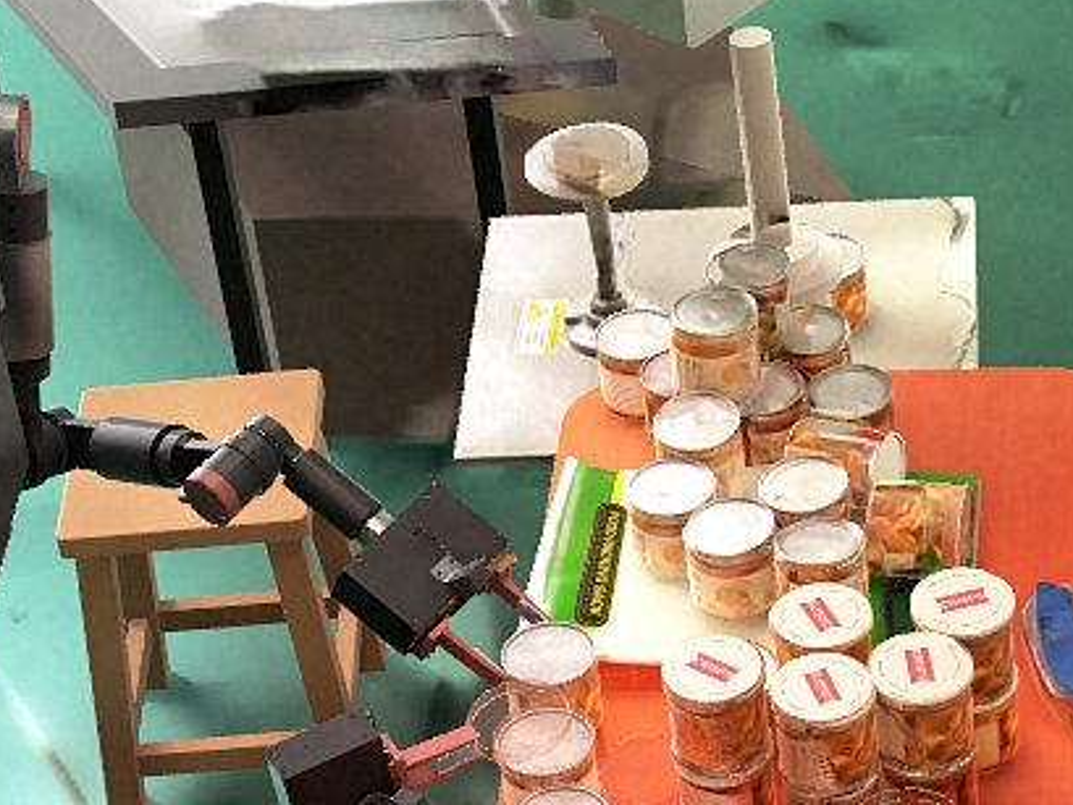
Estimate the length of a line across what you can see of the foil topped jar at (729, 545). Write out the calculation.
Actual span ≈ 11.1 cm
Edges: (729, 498), (729, 620)
Apparent span = 620 - 498 = 122 px
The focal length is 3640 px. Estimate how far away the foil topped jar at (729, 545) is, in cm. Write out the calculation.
Depth = focal length × actual span / apparent span = 3640 × 11.1 / 122 = 331.2 cm
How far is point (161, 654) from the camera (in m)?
4.437
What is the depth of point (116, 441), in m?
3.330
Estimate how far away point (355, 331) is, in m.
4.750
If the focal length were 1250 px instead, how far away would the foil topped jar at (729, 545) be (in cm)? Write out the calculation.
Depth = focal length × actual span / apparent span = 1250 × 11.1 / 122 = 113.7 cm
